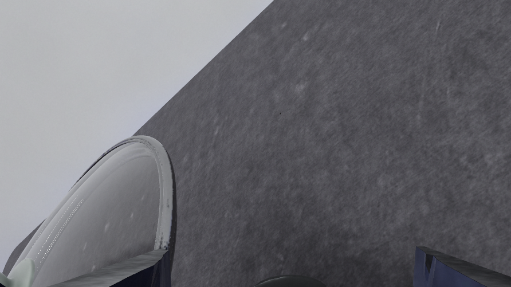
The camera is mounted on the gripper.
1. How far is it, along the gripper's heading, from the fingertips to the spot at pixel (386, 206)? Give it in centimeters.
Roughly 27 cm.
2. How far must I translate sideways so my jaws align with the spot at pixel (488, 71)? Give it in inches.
6 in right.
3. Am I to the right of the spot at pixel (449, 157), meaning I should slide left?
No.
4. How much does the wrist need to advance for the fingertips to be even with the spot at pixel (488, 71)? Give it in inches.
Roughly 11 in.
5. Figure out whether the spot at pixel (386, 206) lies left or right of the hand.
Right.
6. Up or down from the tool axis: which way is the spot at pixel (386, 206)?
Down.
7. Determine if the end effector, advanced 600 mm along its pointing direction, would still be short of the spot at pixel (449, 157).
No.
